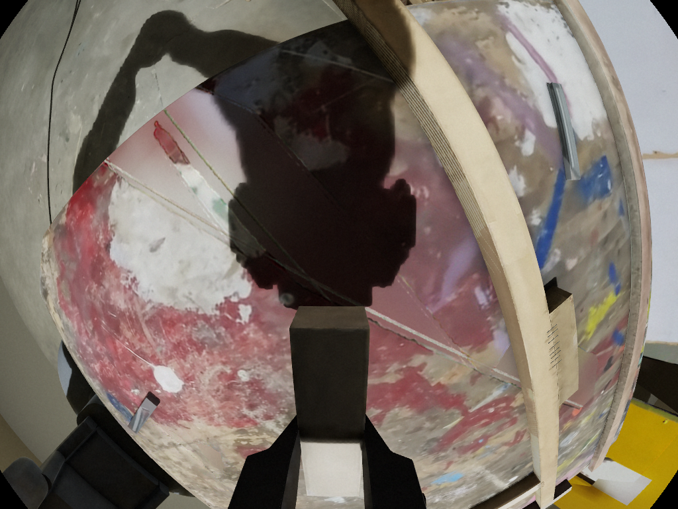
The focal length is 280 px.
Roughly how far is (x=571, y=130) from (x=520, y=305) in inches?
4.93

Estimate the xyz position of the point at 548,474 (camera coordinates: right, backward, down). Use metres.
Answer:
(0.246, -0.182, 0.258)

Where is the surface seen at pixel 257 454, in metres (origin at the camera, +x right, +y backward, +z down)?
(-0.023, -0.062, 0.057)

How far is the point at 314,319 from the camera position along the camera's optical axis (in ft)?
0.266

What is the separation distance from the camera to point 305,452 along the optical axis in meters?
0.082

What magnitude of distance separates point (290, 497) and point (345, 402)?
0.113 ft

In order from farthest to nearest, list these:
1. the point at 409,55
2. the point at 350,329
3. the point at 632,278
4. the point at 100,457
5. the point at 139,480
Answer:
1. the point at 139,480
2. the point at 100,457
3. the point at 632,278
4. the point at 409,55
5. the point at 350,329

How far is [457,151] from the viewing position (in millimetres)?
116

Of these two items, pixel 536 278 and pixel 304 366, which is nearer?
pixel 304 366

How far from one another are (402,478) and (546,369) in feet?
0.525

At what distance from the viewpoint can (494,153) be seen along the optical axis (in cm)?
11.7

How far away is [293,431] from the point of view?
0.256ft

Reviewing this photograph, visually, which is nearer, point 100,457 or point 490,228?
point 490,228

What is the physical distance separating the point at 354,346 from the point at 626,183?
0.265m

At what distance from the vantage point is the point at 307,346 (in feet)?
0.246

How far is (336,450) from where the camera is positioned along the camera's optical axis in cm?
8.1

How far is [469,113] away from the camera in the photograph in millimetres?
113
